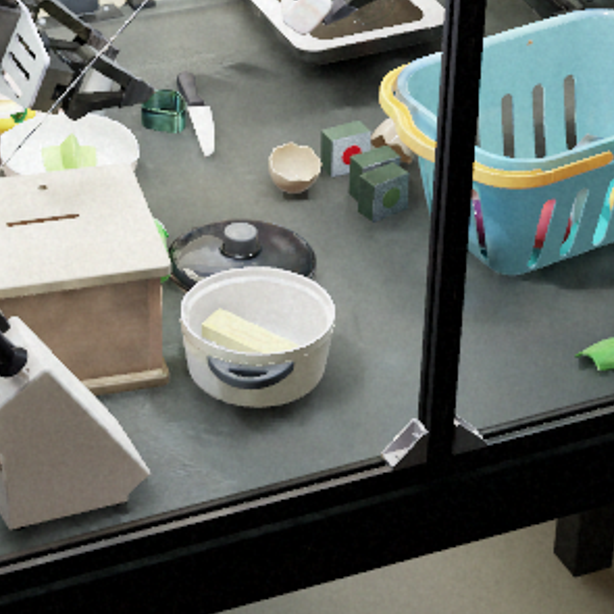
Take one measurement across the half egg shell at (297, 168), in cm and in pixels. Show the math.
Real span ≈ 4.4 cm
Edges: (268, 168), (320, 168)
Span in pixels = 320 − 268 = 52 px
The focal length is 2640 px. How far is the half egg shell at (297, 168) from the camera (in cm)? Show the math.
Depth = focal length × real span ÷ span in pixels = 2640 × 4.4 ÷ 52 = 223.4 cm
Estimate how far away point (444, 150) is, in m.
1.749
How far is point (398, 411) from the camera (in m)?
1.963
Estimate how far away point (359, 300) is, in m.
2.081
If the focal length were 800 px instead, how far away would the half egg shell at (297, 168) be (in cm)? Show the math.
Depth = focal length × real span ÷ span in pixels = 800 × 4.4 ÷ 52 = 67.7 cm
